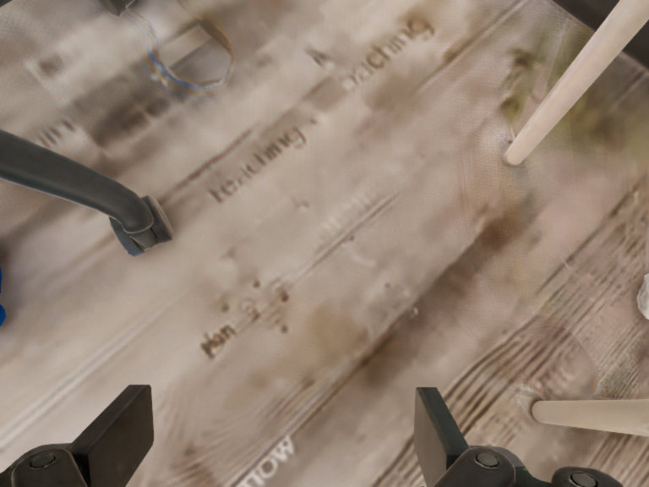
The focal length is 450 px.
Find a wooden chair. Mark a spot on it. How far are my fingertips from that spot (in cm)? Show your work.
Where the fingertips would meet: at (287, 395), depth ≈ 15.9 cm
Wooden chair: at (613, 27), depth ≈ 36.5 cm
Ahead = object depth − fingertip depth = 36.5 − 15.9 = 20.6 cm
Right of the fingertips ≈ 24.9 cm
Down from the fingertips ≈ -23.0 cm
Distance = √(ahead² + right² + down²) = √(20.6² + 24.9² + (-23.0)²) = 39.7 cm
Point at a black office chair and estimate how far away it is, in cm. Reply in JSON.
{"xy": [48, 169], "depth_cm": 43.9}
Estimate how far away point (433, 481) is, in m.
0.119
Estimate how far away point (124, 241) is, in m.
0.486
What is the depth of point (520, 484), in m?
0.101
